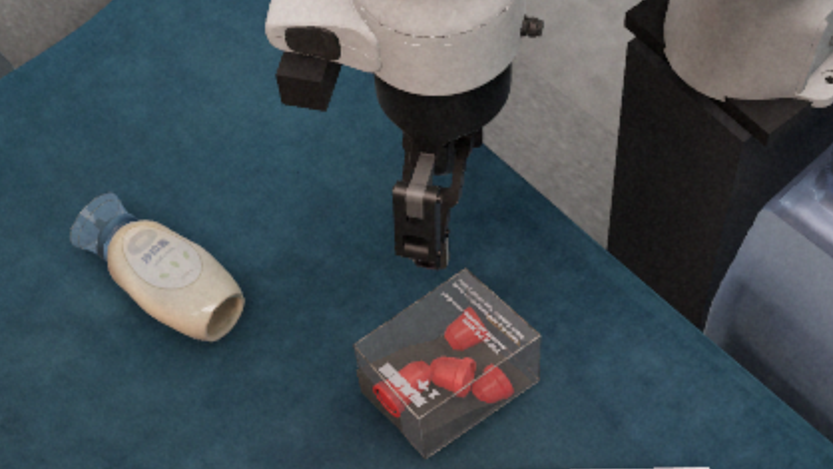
The clear box at 455,382 and the cream sauce bottle at 162,258 sit about 26.7 cm from each other.
The width of the cream sauce bottle is 6.3 cm.
Side to side, the width of the clear box is about 11.1 cm.
The longest visible dimension of the cream sauce bottle is 15.8 cm.
